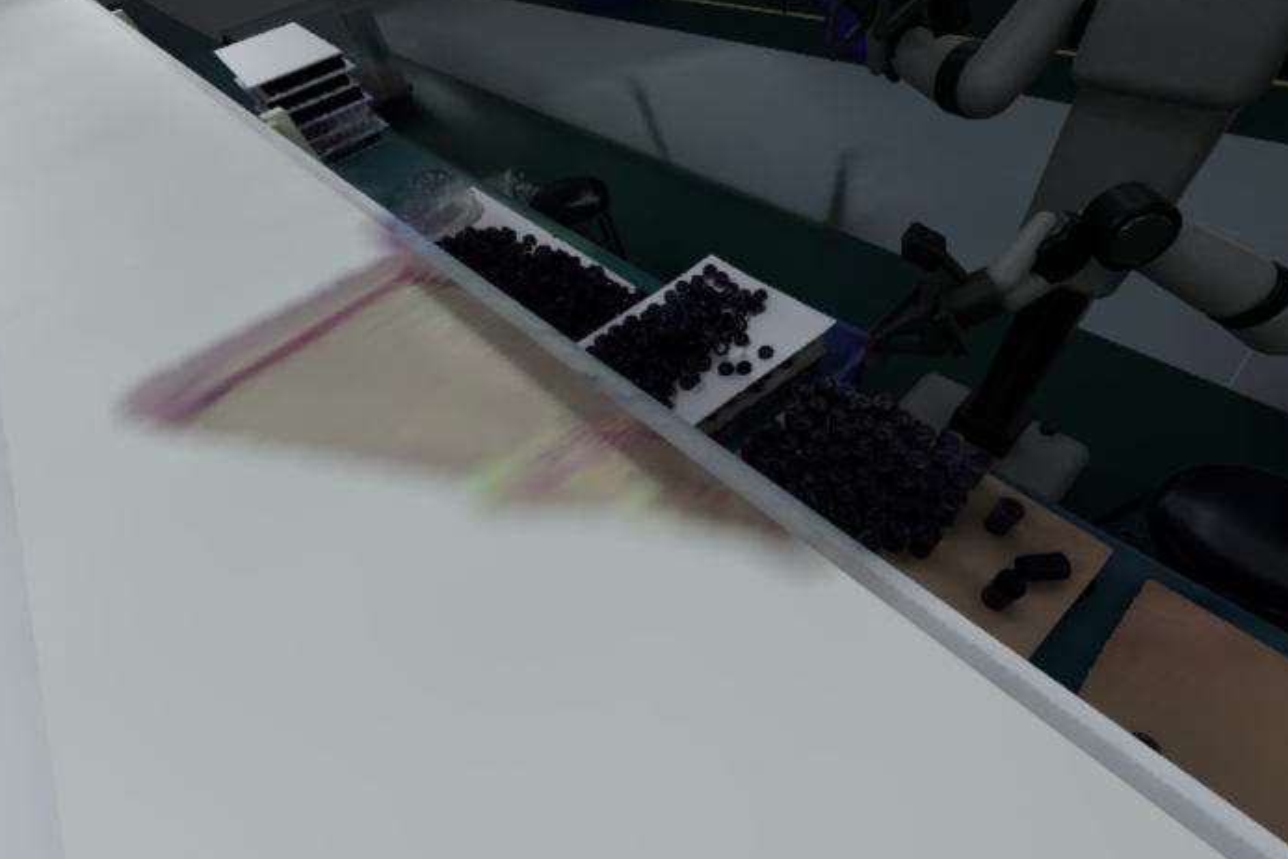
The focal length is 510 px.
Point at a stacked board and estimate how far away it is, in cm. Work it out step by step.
Pixel: (279, 66)
Opposite edges: (230, 70), (319, 37)
Apparent size = √((319 − 230)² + (70 − 37)²) = 95 px
True size ≈ 28.0 cm
Distance = focal length × true size ÷ apparent size = 510 × 28.0 ÷ 95 = 150.3 cm
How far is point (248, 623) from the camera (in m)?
0.34
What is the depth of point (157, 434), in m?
0.46
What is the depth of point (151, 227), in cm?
70.8
